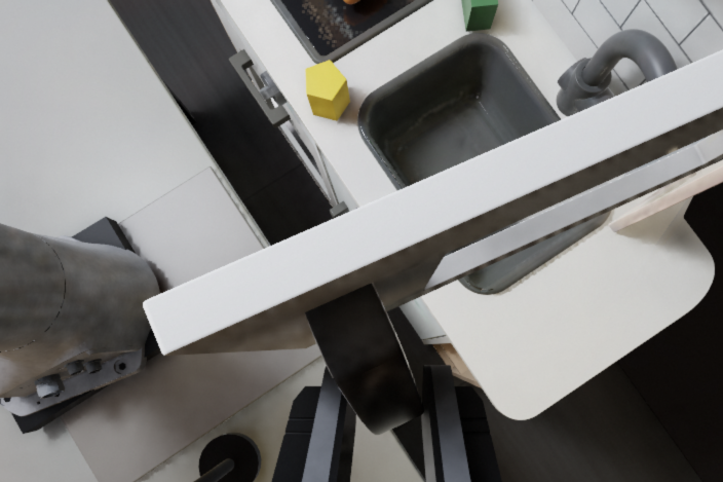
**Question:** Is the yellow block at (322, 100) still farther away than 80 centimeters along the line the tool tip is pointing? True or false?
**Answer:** false

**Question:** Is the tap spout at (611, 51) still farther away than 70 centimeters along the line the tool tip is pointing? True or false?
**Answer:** false

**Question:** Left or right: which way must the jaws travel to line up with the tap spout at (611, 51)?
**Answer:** right

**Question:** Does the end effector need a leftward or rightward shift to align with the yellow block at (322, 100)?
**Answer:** left

